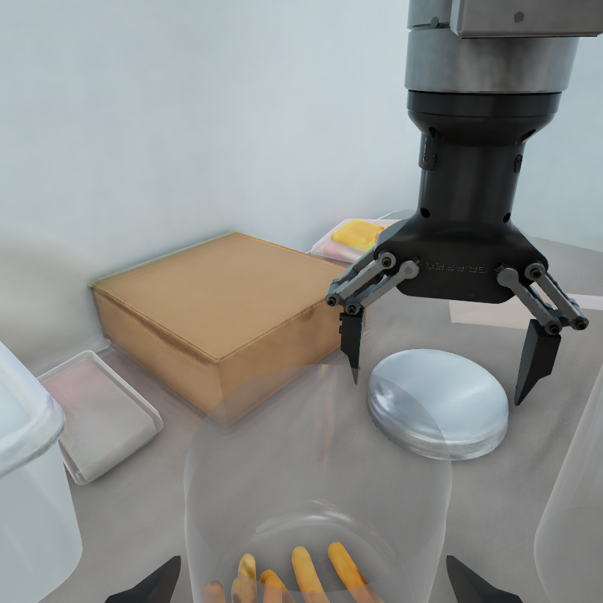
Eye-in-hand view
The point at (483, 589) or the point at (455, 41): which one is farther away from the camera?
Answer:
The point at (455, 41)
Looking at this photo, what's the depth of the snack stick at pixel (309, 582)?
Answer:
19.7cm
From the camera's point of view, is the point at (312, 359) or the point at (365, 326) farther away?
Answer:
The point at (365, 326)
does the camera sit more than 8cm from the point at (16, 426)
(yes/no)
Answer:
Yes
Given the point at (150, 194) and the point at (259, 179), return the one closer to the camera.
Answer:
The point at (150, 194)
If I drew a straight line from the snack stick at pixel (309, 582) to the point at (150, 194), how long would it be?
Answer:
30.6cm
